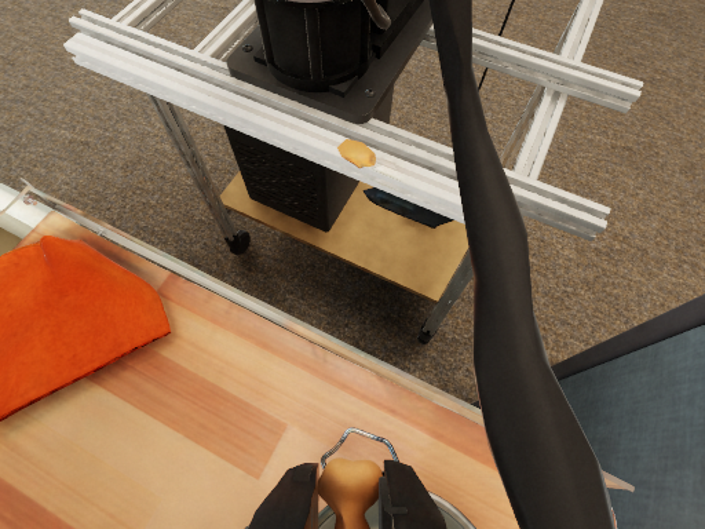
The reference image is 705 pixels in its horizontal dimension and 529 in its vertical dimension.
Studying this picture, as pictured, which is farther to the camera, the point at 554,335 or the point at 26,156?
the point at 26,156

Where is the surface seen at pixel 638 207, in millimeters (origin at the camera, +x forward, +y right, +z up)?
(938, 658, 132)

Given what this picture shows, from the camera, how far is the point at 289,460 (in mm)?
219

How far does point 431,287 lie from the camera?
655mm

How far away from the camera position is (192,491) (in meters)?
0.21

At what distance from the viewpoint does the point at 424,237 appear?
69.5 cm

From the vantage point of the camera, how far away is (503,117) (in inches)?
41.51

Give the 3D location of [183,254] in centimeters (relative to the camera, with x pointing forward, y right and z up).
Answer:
(86.8, -36.0, 2.2)

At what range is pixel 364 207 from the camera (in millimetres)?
720

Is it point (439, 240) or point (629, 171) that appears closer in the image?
point (439, 240)

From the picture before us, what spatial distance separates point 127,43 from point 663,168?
3.746ft

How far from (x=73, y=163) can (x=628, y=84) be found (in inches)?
43.20

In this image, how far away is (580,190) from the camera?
956mm

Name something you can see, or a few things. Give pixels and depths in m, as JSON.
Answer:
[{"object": "chicken leg", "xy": [335, 485], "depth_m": 0.137}]

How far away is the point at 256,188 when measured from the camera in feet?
2.21

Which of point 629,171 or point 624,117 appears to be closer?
point 629,171

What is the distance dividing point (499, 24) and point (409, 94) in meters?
0.41

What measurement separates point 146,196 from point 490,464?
0.94 meters
